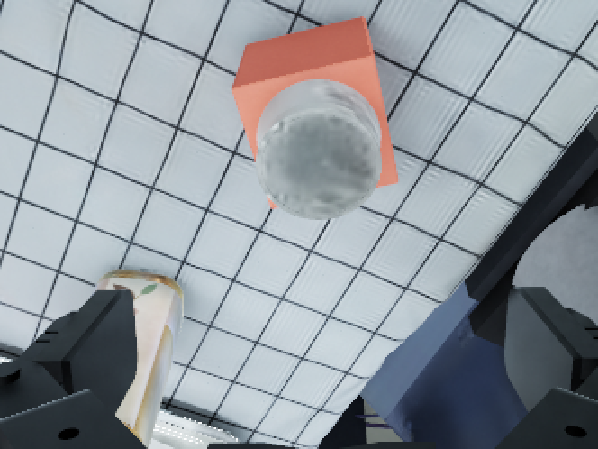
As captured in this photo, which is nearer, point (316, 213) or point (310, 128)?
point (310, 128)

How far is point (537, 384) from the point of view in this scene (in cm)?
12.6

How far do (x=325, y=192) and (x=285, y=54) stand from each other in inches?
3.15

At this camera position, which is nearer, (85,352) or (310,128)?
(85,352)

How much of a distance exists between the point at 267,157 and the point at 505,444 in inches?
8.94

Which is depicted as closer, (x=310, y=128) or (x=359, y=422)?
(x=310, y=128)

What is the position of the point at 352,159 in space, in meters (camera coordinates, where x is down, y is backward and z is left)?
(-0.030, -0.291, -0.024)

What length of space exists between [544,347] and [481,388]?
53.1 cm

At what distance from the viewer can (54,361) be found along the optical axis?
11.1 centimetres

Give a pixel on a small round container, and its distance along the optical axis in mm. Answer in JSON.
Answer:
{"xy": [301, 92], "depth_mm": 294}

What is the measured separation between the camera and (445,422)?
2.161ft

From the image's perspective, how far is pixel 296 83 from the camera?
30.3cm

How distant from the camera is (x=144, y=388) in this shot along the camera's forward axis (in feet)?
1.228

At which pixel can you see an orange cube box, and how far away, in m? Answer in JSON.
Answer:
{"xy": [323, 54], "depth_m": 0.314}

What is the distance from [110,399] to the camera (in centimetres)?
13.2

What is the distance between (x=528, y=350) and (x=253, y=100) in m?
0.211

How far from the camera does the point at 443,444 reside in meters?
0.648

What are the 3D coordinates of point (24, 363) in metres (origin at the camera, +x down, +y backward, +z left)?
(0.023, -0.108, 0.046)

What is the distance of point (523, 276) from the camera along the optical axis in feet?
1.391
